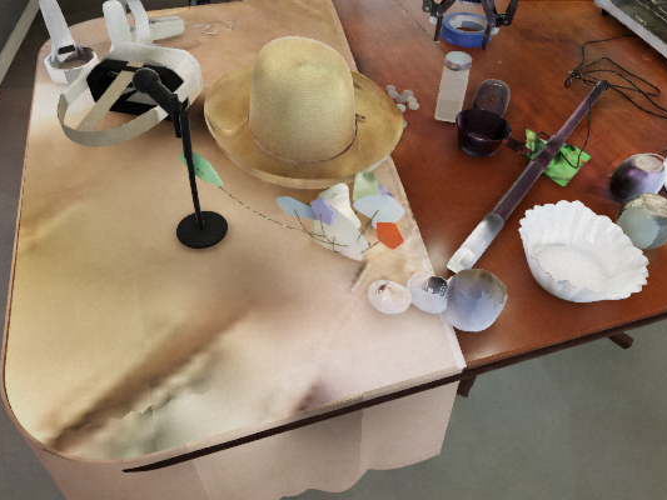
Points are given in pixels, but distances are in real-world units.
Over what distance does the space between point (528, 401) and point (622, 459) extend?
0.819 feet

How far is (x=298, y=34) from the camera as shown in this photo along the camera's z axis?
3.617 feet

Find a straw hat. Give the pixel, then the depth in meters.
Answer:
(289, 134), 0.756 meters

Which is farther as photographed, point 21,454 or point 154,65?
point 21,454

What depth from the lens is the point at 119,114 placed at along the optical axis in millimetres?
892

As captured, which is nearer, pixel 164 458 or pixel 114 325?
pixel 164 458

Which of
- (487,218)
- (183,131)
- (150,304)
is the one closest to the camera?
(183,131)

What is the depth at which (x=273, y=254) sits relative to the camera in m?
0.685

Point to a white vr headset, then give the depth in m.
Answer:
(109, 79), 0.878 m

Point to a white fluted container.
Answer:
(590, 253)

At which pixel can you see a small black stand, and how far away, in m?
[200, 233], 0.697 m

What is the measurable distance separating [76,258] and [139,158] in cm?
21.1

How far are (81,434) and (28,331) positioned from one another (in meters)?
0.156

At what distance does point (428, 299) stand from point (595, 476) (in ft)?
3.244

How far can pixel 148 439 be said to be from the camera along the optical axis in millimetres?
517

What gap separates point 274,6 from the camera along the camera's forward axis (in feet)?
3.905

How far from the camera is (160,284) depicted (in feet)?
2.125

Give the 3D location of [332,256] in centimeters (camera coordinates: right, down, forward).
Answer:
(-0.2, 0.9, 68.4)

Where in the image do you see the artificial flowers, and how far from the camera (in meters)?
(333, 231), 0.662 meters

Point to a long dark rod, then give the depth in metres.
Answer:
(514, 196), 0.735 metres

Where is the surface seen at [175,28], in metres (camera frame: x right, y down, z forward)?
(-0.325, -0.457, 1.063)

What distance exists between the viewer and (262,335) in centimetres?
60.1

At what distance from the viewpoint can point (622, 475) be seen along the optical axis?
4.182ft
